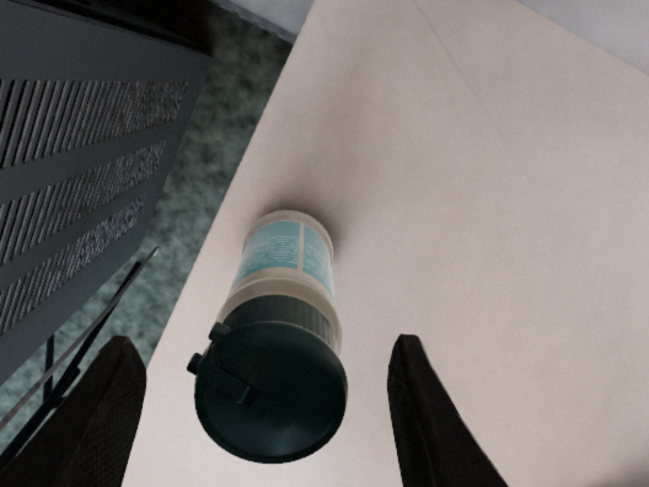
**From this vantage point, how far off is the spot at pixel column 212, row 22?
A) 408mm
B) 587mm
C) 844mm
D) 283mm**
C

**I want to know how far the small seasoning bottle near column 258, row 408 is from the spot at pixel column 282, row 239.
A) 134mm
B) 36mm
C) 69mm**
C

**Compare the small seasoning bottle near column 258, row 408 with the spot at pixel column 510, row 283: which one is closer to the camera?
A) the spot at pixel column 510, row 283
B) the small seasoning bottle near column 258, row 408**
B

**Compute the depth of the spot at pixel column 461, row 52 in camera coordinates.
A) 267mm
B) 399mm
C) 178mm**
C

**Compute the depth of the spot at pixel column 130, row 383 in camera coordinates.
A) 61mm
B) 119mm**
B

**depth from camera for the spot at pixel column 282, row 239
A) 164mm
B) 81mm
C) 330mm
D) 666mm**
A

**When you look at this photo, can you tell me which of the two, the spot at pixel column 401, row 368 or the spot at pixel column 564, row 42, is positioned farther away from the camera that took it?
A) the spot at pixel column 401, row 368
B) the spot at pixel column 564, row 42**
B

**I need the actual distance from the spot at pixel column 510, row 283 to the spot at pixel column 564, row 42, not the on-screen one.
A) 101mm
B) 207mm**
A

